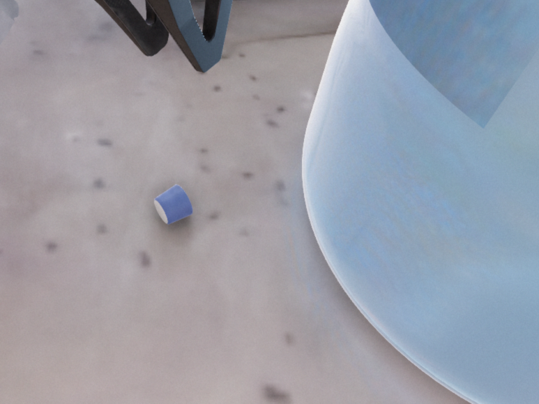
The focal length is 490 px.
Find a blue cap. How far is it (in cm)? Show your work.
Location: (172, 201)
Edges: (166, 190), (180, 219)
Size in pixels = √((180 − 166)² + (219 − 190)²) = 32 px
Physical size ≈ 1.8 cm
Distance from the camera = focal length × physical size / size in pixels = 490 × 1.8 / 32 = 27.6 cm
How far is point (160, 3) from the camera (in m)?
0.188
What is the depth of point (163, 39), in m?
0.252
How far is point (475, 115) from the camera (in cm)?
14.5
